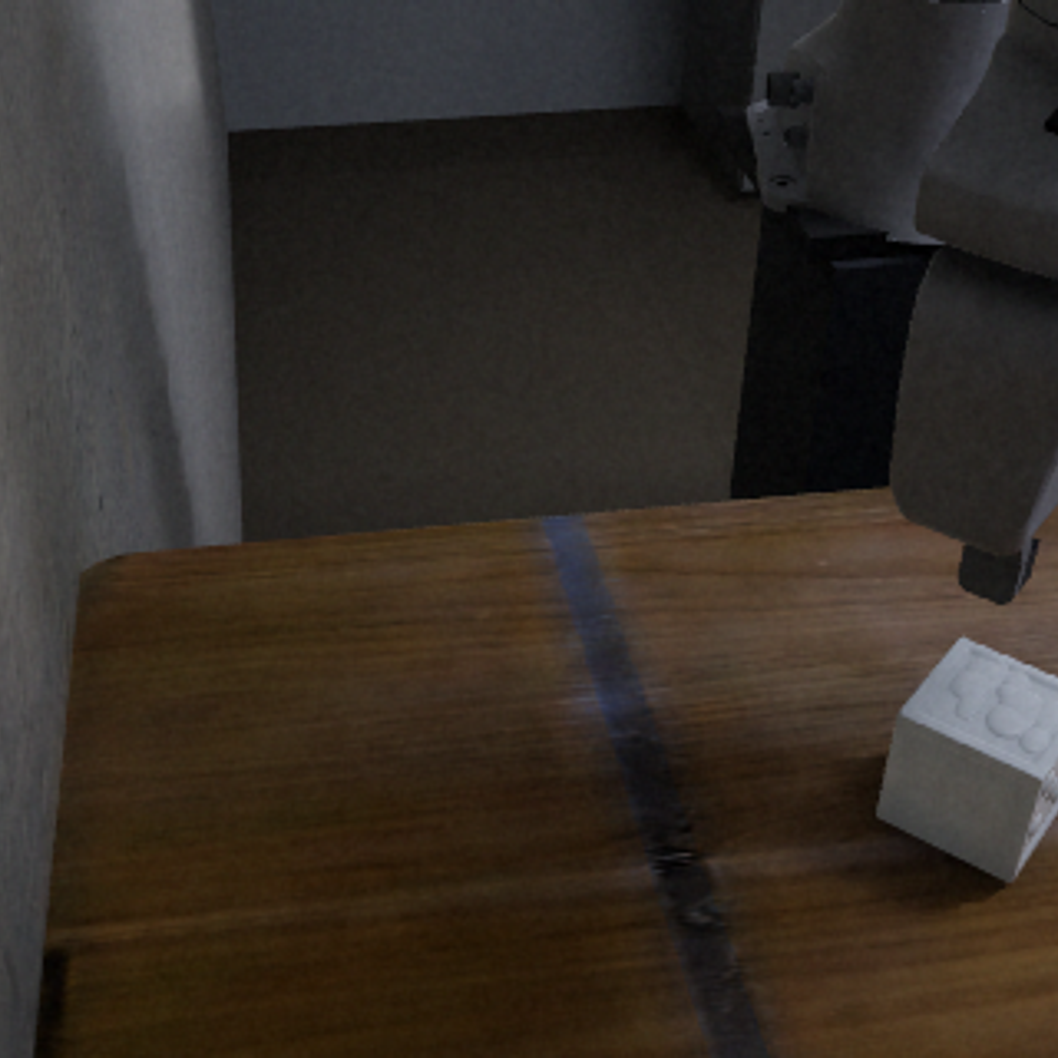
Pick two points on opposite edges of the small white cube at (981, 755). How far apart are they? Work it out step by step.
Real span ≈ 7.4 cm
Edge pixels: (937, 845), (1027, 665)
Span in pixels = √((1027 - 937)² + (845 - 665)²) = 201 px
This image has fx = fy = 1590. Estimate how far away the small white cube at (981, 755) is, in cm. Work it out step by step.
Distance = focal length · real span / span in pixels = 1590 · 7.4 / 201 = 58.5 cm
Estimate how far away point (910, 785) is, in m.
0.577
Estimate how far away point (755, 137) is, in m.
1.058
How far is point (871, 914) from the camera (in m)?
0.558
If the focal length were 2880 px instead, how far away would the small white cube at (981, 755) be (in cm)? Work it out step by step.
Distance = focal length · real span / span in pixels = 2880 · 7.4 / 201 = 106.0 cm
